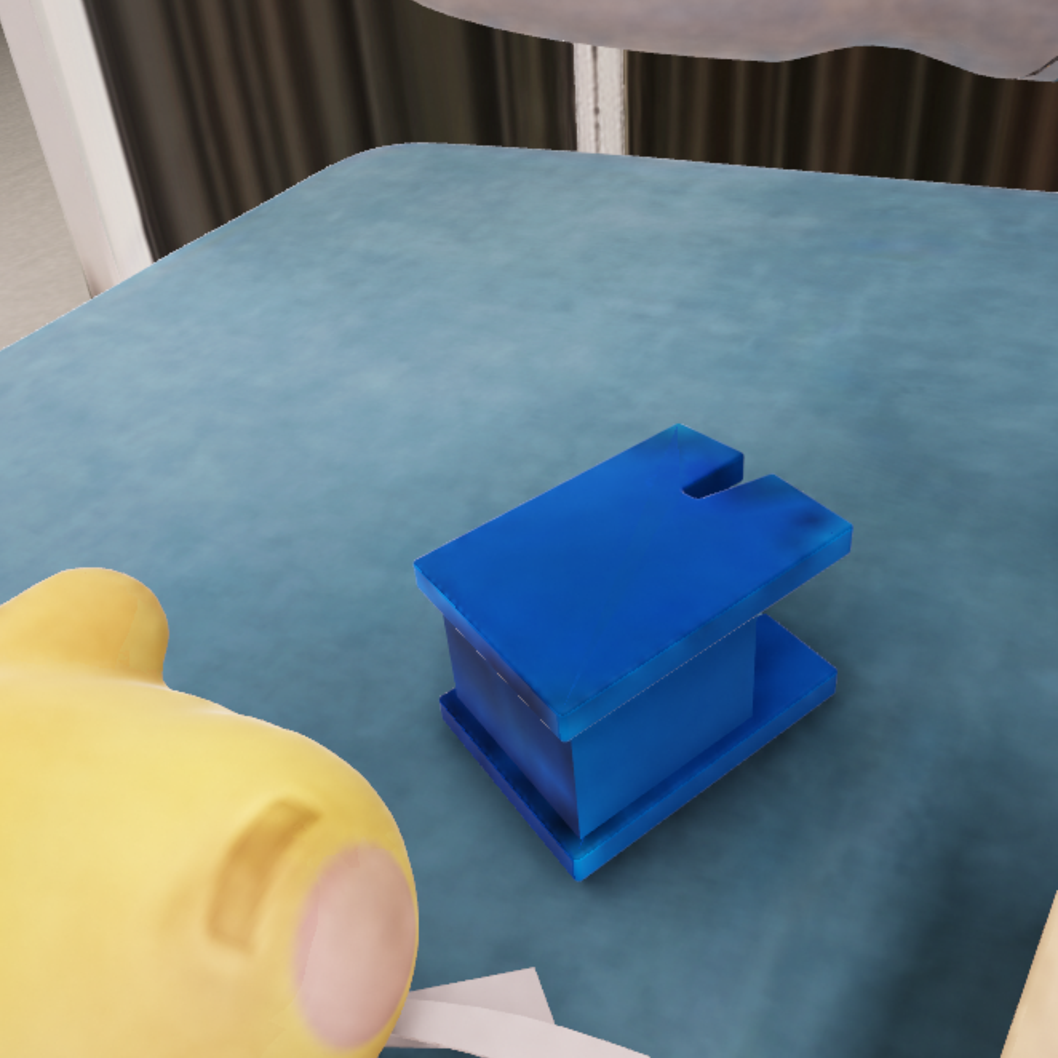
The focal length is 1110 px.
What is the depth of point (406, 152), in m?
0.702
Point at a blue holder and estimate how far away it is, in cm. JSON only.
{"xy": [609, 737], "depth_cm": 24.1}
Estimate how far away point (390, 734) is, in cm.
29.9
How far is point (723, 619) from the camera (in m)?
0.241
